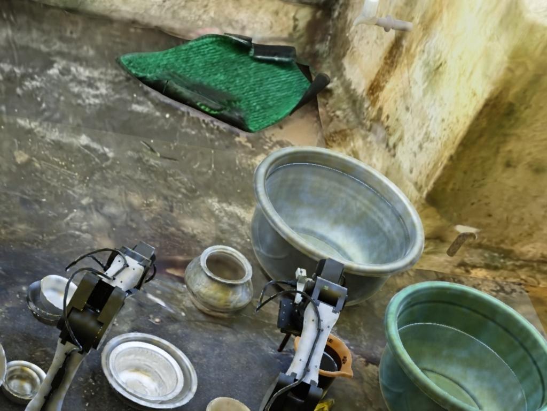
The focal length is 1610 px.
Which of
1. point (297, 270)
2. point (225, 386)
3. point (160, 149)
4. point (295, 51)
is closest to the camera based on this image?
point (297, 270)

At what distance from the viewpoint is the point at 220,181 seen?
14.164ft

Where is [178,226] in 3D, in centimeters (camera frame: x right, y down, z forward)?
(-24.2, 5.4, 410.3)

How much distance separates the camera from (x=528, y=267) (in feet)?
14.878

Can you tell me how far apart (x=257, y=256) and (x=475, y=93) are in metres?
0.705

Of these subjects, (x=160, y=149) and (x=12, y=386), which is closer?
(x=12, y=386)

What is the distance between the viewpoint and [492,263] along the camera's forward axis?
14.723 feet

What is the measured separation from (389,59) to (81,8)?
0.900 meters

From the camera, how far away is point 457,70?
425.0 centimetres

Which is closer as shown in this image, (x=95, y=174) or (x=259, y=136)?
(x=95, y=174)

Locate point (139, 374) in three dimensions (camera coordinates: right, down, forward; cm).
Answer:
(-30.4, 38.2, 363.5)

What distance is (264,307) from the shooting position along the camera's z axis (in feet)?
13.094

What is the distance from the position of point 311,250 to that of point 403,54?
90.5 cm

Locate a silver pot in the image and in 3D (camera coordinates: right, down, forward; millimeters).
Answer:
[215,268], at (-143, 155, 3978)

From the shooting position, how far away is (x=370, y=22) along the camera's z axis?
14.626 feet

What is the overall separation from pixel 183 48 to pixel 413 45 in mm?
679

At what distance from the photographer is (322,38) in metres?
4.948

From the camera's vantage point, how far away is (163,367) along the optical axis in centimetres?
362.8
